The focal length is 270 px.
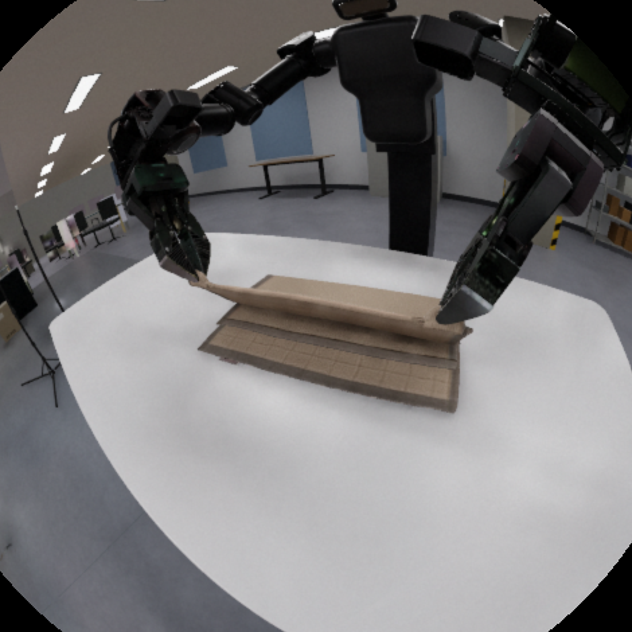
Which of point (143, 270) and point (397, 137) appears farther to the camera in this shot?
point (143, 270)

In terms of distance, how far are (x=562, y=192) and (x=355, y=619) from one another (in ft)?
0.977

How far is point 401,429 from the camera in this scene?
23.1 cm

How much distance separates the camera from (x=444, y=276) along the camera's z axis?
0.451m

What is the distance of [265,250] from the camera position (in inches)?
24.63

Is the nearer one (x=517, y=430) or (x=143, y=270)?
(x=517, y=430)

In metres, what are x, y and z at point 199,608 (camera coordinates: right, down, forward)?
(-0.377, 0.983, 0.462)

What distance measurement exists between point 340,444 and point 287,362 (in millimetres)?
121

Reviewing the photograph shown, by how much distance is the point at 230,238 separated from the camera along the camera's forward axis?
2.453ft

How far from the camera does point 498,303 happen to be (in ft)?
1.216

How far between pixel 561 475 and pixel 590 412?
10.4cm

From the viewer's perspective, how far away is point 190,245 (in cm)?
31.8

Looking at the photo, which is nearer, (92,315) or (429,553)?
(429,553)

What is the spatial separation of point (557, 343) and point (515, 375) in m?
0.118

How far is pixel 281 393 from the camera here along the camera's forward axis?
0.282m

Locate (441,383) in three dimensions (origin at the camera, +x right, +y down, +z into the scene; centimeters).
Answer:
(13.4, 7.1, 26.3)

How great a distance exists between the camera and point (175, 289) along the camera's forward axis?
0.519 metres
